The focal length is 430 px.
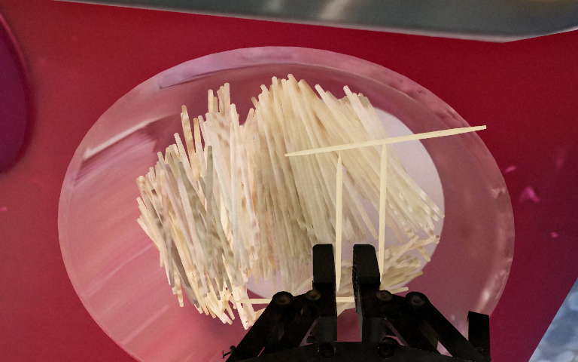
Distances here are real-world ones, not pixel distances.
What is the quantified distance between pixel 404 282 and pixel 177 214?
0.321 feet

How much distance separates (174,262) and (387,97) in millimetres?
100

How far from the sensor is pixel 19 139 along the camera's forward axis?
0.522 ft

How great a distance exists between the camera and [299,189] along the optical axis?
15.6 cm

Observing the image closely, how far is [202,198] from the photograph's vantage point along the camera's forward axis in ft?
0.525

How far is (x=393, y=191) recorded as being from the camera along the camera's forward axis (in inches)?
6.08

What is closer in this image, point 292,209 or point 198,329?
point 292,209

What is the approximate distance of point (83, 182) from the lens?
5.21 inches

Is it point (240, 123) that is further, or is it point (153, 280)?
point (153, 280)

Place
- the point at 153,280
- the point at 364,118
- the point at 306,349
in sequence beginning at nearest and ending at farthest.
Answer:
the point at 306,349, the point at 364,118, the point at 153,280

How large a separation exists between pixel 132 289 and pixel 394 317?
0.101 m

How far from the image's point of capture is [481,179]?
0.418 ft

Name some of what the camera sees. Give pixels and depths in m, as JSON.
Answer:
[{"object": "tan wooden skewer", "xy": [338, 214], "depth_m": 0.158}]

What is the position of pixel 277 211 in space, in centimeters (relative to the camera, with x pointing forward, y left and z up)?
(16.1, 0.4, -1.1)

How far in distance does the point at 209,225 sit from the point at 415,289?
88mm

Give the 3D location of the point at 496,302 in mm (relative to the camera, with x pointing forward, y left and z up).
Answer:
(145, -70, -41)

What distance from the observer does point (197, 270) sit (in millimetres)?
169

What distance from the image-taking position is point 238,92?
145 millimetres
